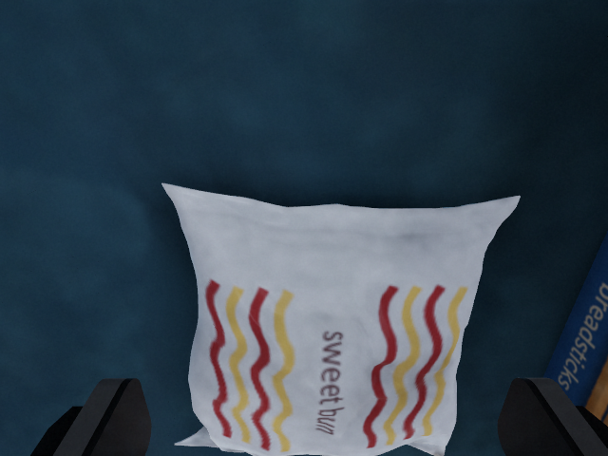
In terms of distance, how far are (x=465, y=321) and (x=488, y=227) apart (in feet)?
0.085

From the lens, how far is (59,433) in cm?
7.1

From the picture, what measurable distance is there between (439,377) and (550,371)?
65mm

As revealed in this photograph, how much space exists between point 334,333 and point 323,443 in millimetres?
41

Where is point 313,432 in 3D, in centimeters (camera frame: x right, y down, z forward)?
(0.3, 5.9, 10.4)

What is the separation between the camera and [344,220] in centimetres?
9.0

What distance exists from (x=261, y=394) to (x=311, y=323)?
0.026 meters

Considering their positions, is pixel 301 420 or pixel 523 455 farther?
pixel 301 420

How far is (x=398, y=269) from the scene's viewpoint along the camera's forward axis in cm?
8.9

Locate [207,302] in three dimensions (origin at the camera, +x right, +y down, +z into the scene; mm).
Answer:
(-25, 19, 93)

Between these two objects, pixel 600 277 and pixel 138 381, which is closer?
pixel 138 381

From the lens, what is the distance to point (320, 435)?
104mm

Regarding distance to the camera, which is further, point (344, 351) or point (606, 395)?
point (606, 395)

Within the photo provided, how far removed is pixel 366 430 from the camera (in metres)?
0.105

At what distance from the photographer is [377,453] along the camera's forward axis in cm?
11.3

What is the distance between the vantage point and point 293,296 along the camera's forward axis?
86 mm

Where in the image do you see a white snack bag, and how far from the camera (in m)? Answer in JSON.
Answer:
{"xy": [324, 290], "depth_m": 0.084}

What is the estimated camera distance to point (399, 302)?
0.296 ft
